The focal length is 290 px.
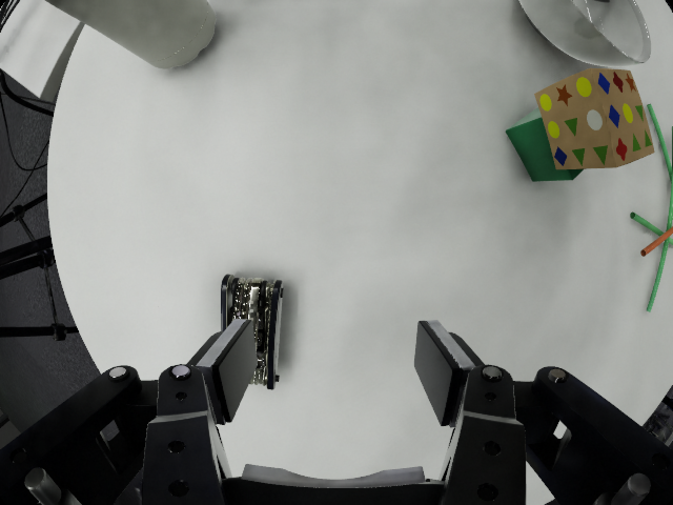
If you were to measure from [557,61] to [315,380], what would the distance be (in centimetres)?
37.4

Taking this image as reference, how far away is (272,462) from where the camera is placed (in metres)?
0.248

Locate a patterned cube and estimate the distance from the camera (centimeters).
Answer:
(605, 136), 9.2 centimeters

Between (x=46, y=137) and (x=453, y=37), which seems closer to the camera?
(x=453, y=37)

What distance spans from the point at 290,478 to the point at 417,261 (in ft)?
0.609

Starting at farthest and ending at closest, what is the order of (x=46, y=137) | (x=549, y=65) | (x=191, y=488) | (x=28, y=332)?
(x=46, y=137) > (x=28, y=332) > (x=549, y=65) > (x=191, y=488)

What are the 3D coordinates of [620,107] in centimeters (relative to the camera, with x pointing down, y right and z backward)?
(-7.8, 15.3, -8.5)

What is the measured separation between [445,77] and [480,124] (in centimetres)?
4.5

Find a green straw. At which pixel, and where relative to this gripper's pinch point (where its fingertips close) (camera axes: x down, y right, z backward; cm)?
(659, 276), offset (-0.5, 41.8, -8.4)

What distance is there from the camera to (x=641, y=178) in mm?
189

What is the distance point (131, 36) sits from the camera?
0.111 m

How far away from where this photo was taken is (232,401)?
0.076 metres

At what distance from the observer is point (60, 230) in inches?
7.97

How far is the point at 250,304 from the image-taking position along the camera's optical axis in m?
0.187

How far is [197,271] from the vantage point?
8.22 inches

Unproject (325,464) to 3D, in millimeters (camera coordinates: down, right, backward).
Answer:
(226, -12, -247)

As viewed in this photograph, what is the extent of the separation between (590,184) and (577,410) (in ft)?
0.865

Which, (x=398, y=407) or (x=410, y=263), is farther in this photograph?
(x=398, y=407)

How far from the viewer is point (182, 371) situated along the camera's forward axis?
6.1 cm
